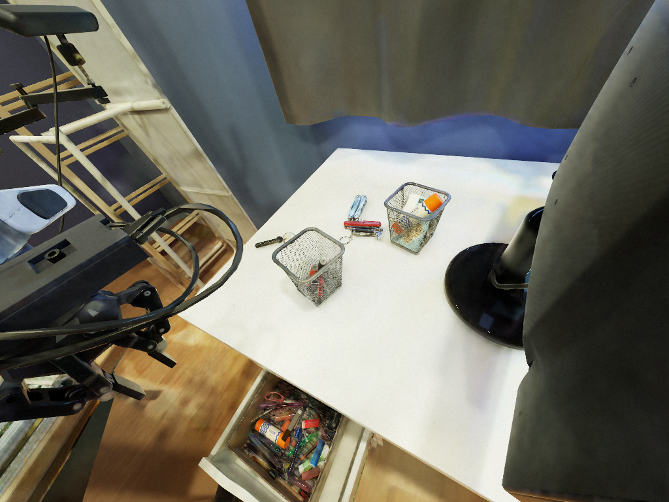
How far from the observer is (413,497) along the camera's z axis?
0.754 m

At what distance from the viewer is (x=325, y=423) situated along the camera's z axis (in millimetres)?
588

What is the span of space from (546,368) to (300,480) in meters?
0.599

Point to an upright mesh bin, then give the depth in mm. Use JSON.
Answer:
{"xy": [430, 235], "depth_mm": 479}

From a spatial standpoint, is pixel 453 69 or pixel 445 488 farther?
pixel 445 488

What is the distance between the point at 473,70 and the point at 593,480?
0.697 meters

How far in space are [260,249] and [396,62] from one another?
536mm

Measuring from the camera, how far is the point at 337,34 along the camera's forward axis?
60.7cm

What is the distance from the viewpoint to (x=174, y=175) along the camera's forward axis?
120.7 centimetres

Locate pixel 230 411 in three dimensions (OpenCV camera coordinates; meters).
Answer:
(-0.445, 0.688, 1.002)

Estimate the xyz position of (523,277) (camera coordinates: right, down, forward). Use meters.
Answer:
(0.269, 0.038, 0.333)

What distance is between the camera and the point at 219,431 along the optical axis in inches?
37.80

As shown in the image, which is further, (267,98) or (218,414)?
(218,414)

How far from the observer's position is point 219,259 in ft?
5.419

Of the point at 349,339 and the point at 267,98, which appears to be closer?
the point at 349,339

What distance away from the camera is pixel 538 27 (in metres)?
0.446

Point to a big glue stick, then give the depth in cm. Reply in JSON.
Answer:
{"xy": [265, 430], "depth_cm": 59.5}

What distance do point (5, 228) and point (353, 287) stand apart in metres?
0.406

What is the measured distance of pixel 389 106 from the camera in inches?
24.12
